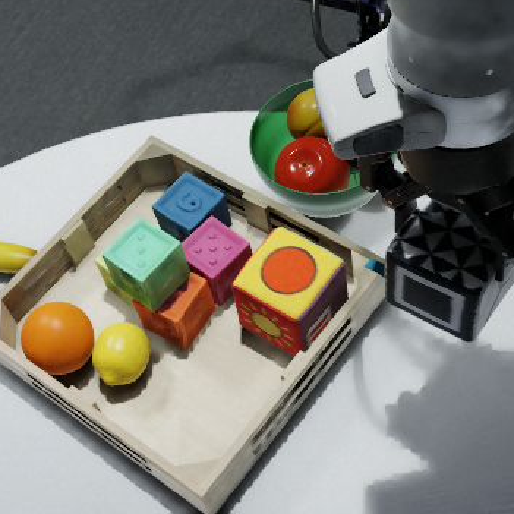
Determine the physical width of the green cube located at column 135, row 259. -> 7.5 centimeters.
Determine the physical width of the yellow lemon. -> 5.3 centimeters.
Roughly how far is the orange cube located at column 177, row 317 from the green cube located at column 135, row 259 in the actual scene? -> 6.8 centimeters.
